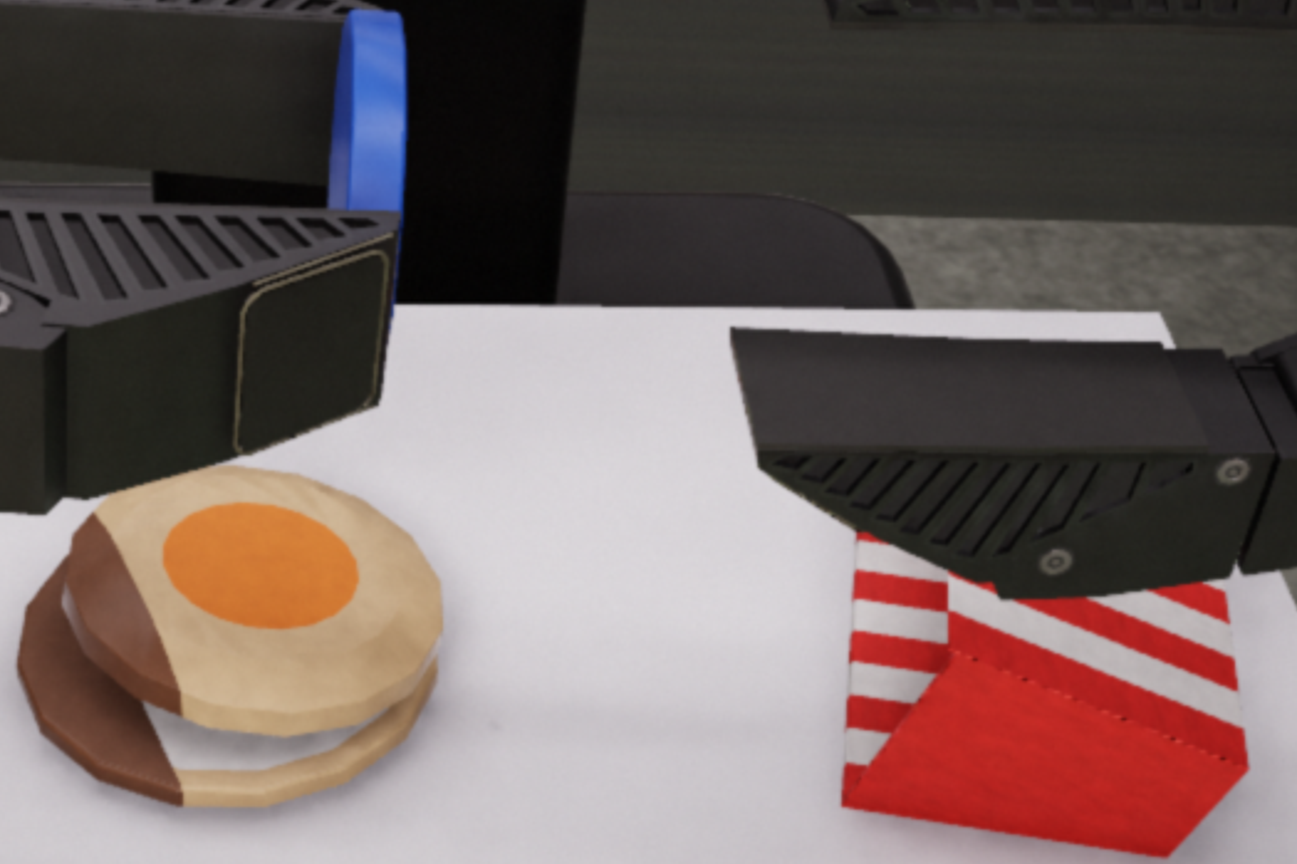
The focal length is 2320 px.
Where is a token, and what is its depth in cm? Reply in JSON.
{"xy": [372, 85], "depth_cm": 28.8}
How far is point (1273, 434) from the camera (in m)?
0.33
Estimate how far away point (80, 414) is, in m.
0.27
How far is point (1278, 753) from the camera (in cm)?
48.8
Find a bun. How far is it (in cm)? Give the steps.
Pixel: (179, 615)
Endpoints: (20, 636), (440, 636)
Size in the image = 440 - 20 = 420 px
Actual size ≈ 8.7 cm
Distance = focal length * actual size / size in the image = 2320 * 8.7 / 420 = 48.1 cm
